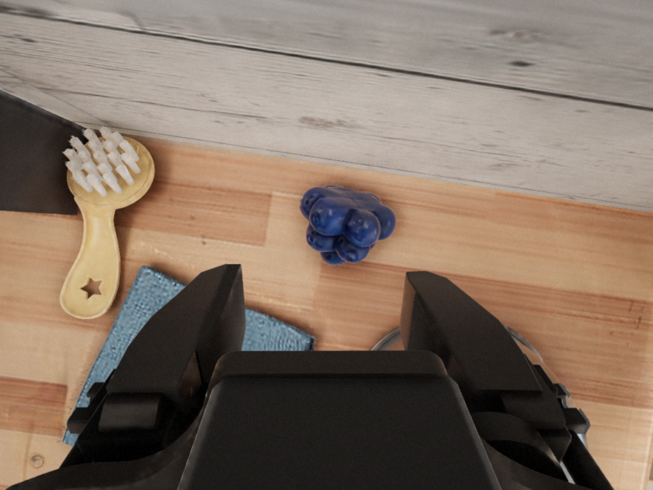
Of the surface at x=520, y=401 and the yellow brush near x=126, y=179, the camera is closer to the surface at x=520, y=401.
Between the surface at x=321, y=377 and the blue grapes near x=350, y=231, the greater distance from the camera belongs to the blue grapes near x=350, y=231.
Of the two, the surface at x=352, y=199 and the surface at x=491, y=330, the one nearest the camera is the surface at x=491, y=330.
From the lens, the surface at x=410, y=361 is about 1.6 in away.
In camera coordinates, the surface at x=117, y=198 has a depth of 7.1 in.
